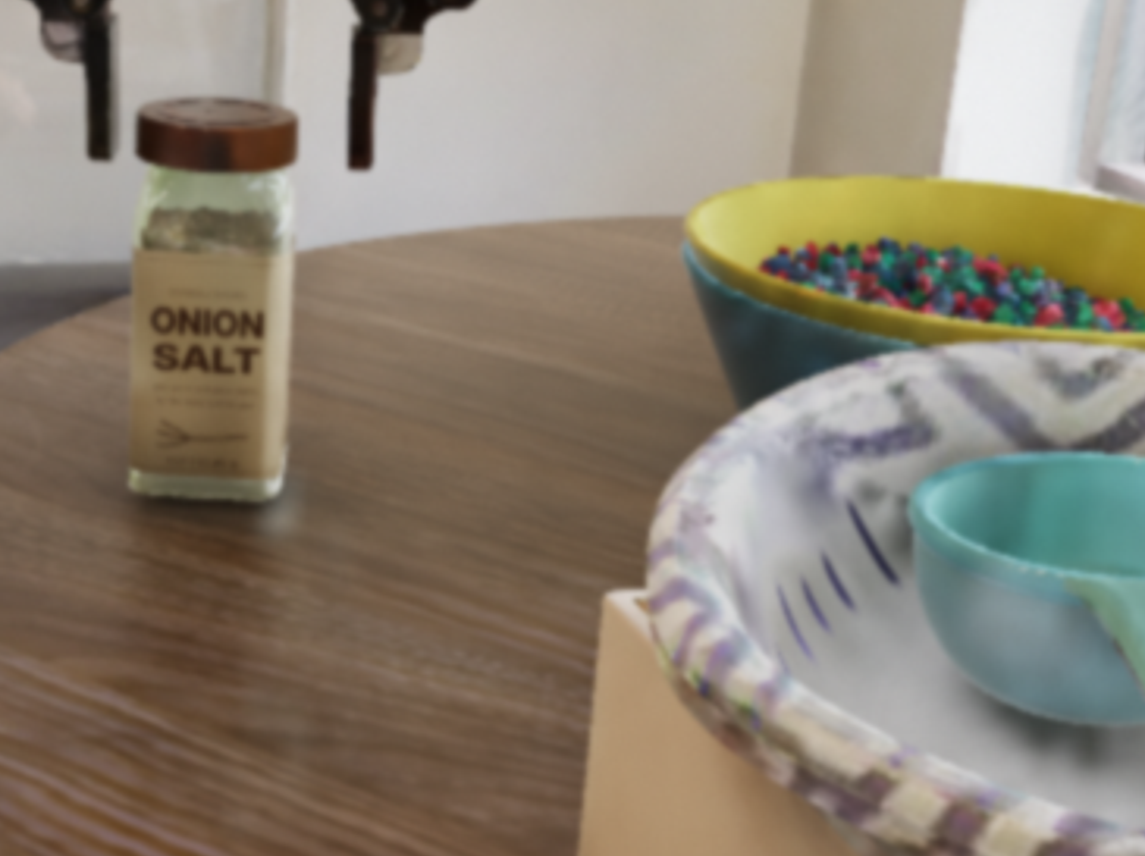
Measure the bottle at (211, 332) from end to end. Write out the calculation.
Real span: about 9.2 cm
Endpoints: (209, 497), (214, 172)
Span in the image = sqrt((214 - 209)^2 + (497 - 172)^2) = 325 px
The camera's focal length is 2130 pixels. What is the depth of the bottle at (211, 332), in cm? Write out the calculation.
Distance from the camera = focal length * real span / span in the image = 2130 * 9.2 / 325 = 60.3 cm
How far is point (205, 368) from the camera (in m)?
0.59
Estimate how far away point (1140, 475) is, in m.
0.38
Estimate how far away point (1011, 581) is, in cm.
33.4
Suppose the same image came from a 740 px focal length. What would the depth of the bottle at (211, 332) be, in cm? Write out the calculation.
Distance from the camera = focal length * real span / span in the image = 740 * 9.2 / 325 = 20.9 cm
